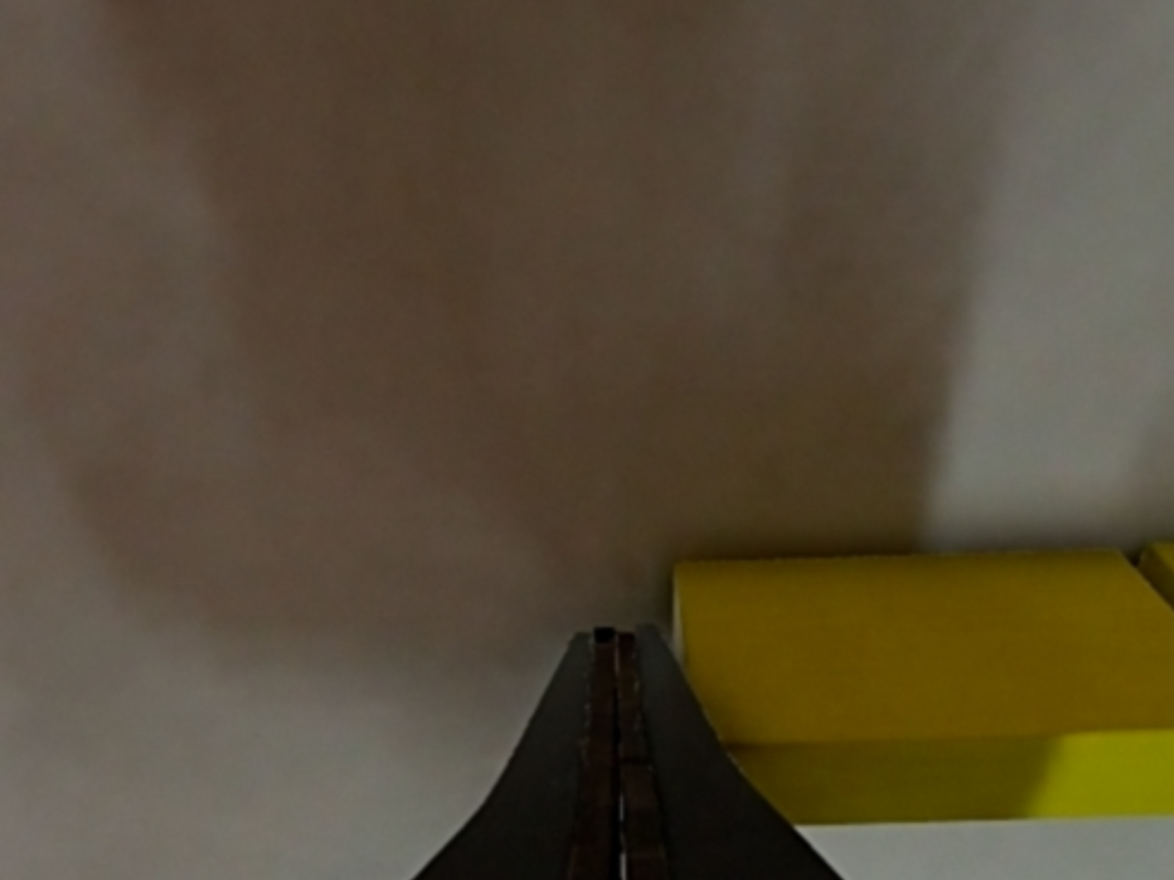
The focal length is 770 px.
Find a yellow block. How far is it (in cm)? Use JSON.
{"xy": [1065, 692], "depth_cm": 8.1}
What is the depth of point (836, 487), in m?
0.097
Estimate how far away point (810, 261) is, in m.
0.082
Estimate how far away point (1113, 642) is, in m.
0.087
